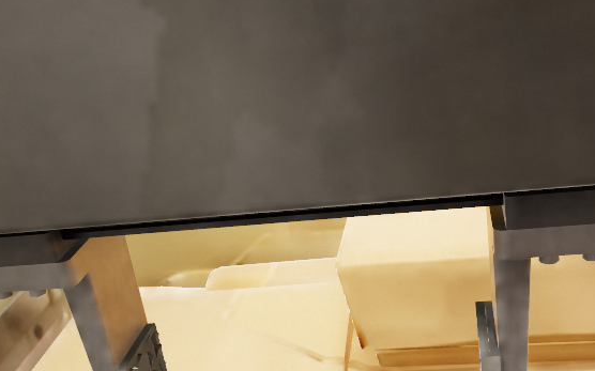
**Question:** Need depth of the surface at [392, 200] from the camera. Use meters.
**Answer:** 0.149 m

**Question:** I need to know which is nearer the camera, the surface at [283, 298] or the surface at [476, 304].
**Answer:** The surface at [476, 304]

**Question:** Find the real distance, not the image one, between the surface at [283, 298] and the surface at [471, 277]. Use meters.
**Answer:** 0.133 m

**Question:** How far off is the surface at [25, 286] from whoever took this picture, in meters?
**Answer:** 0.171 m

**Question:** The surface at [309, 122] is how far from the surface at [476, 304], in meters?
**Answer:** 0.071 m

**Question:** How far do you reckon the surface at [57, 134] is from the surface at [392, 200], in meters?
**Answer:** 0.064 m

